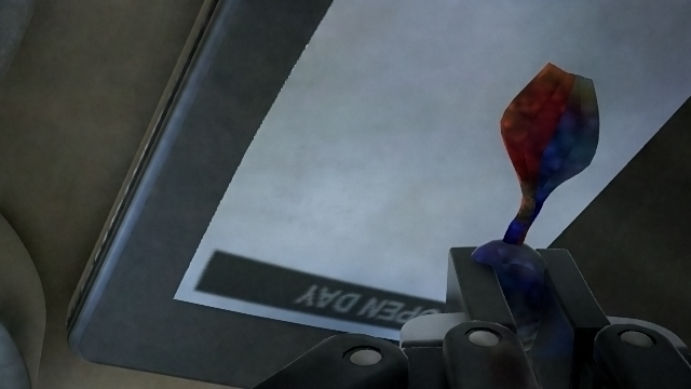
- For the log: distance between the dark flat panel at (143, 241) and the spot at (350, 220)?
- 54 millimetres
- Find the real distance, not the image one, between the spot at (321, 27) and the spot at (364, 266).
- 78 millimetres
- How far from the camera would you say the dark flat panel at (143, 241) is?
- 207 millimetres
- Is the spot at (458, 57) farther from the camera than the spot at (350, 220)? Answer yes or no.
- no
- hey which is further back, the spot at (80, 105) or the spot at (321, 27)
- the spot at (80, 105)
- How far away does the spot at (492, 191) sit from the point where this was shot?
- 211 millimetres
